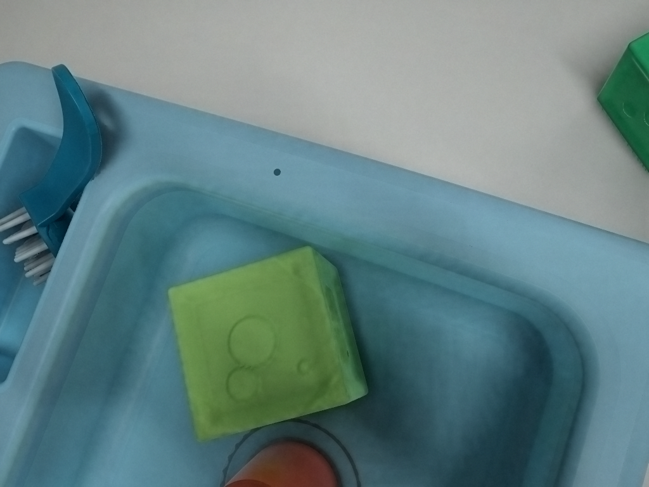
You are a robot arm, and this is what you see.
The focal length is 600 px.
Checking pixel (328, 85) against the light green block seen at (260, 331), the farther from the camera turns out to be pixel (328, 85).
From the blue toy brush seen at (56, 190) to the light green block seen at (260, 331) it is 3.7 inches.
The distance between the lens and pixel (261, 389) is 8.0 inches.
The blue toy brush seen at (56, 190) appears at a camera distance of 8.9 inches.
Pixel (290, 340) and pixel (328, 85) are 6.3 inches apart.
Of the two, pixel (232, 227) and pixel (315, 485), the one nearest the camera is pixel (315, 485).
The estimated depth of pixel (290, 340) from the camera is 8.0 inches.
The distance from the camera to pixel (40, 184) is 9.0 inches.
